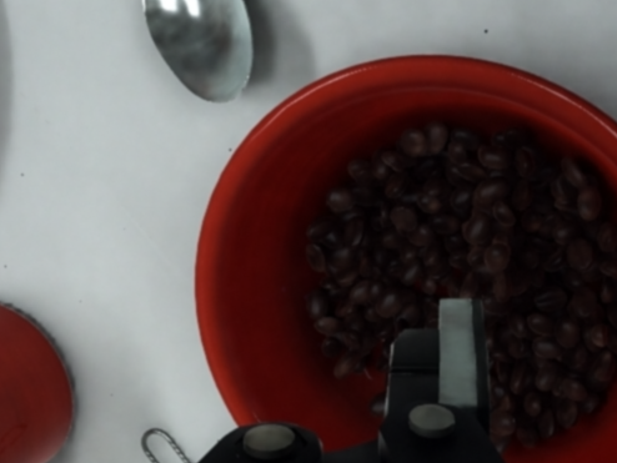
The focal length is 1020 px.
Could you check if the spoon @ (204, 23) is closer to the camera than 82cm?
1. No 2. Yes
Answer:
2.
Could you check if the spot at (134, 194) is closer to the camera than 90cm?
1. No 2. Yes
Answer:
2.
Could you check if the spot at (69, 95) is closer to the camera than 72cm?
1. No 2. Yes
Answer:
2.
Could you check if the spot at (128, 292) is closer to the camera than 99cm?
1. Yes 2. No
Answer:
1.
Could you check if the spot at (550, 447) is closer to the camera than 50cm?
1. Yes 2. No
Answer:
1.
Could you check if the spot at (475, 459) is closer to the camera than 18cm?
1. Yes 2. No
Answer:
1.
